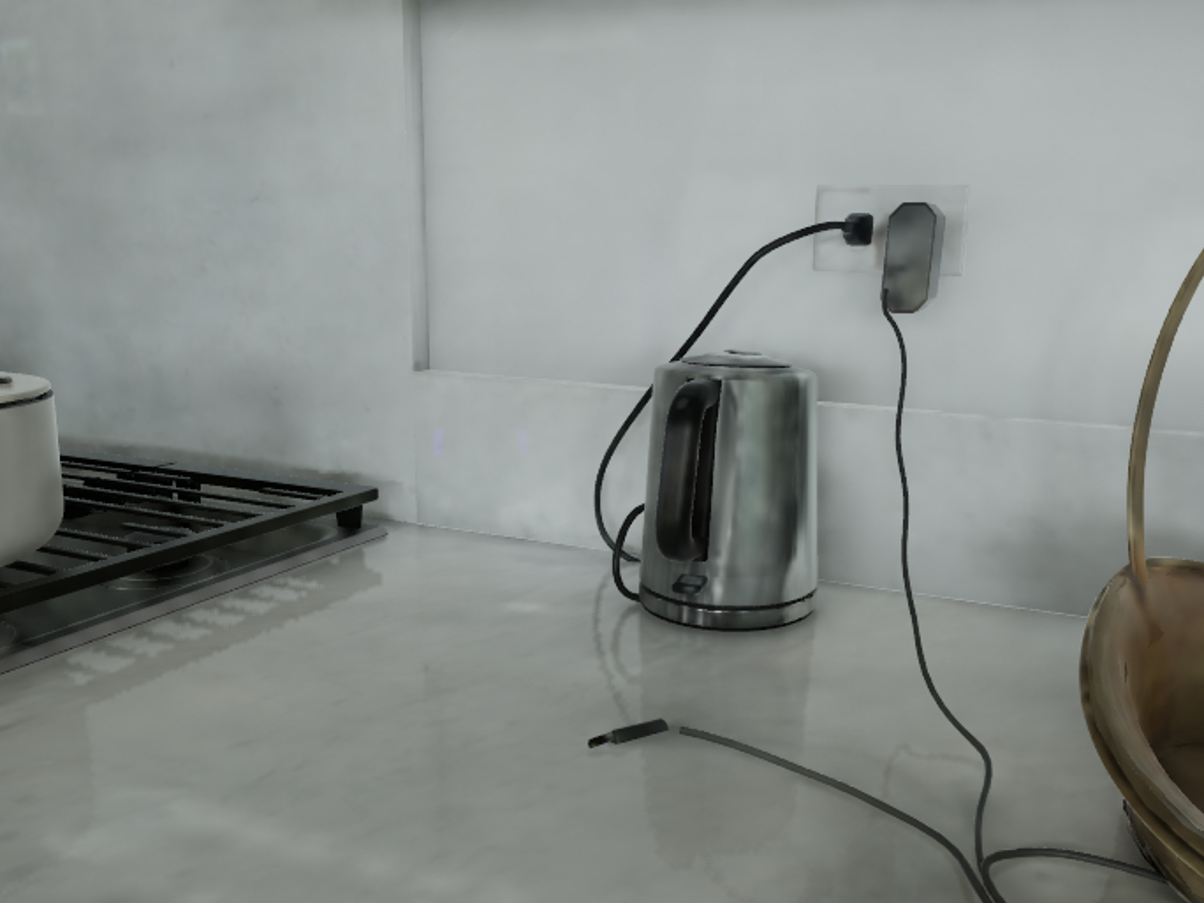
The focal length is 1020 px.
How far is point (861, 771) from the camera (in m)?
0.541
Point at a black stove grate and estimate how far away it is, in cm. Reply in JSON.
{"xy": [352, 506], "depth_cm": 91.5}
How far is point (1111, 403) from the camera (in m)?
0.784
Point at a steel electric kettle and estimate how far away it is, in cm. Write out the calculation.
Location: (763, 409)
Edges: (728, 350), (728, 610)
Size in pixels = 610 - 350 = 260 px
Physical size: about 18.8 cm
Distance = focal length * physical size / size in pixels = 1020 * 18.8 / 260 = 73.8 cm
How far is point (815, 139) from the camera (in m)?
0.826
